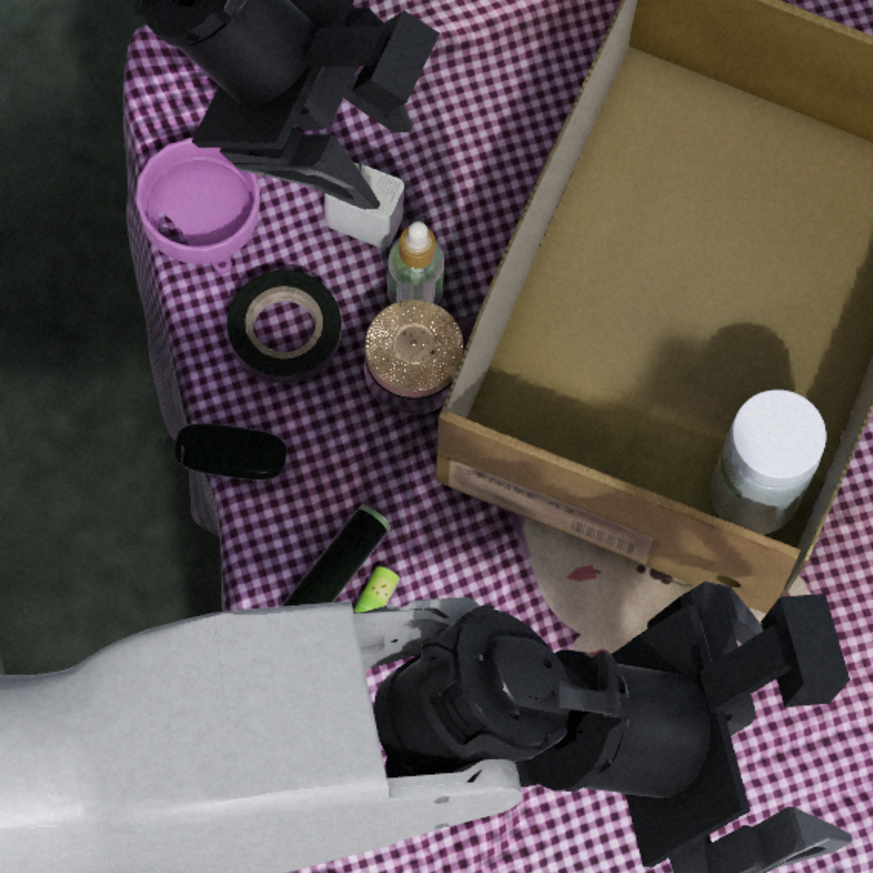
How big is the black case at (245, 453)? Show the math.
True size ≈ 6.1 cm
Edges: (175, 444), (285, 458)
Size in pixels = √((285 - 175)² + (458 - 444)²) = 111 px
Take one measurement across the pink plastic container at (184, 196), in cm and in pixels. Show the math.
True size ≈ 7.1 cm
Edges: (139, 174), (253, 231)
Size in pixels = √((253 - 139)² + (231 - 174)²) = 127 px
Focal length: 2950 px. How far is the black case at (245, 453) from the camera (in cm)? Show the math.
Distance from the camera = focal length · true size / size in pixels = 2950 · 6.1 / 111 = 162.1 cm
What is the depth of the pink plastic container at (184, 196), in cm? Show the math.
Distance from the camera = focal length · true size / size in pixels = 2950 · 7.1 / 127 = 164.9 cm
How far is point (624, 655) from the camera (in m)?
1.368
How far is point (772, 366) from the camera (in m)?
1.657
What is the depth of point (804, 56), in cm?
164.5
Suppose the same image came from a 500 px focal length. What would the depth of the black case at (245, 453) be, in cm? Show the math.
Distance from the camera = focal length · true size / size in pixels = 500 · 6.1 / 111 = 27.5 cm
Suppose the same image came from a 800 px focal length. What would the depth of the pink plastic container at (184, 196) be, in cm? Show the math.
Distance from the camera = focal length · true size / size in pixels = 800 · 7.1 / 127 = 44.7 cm
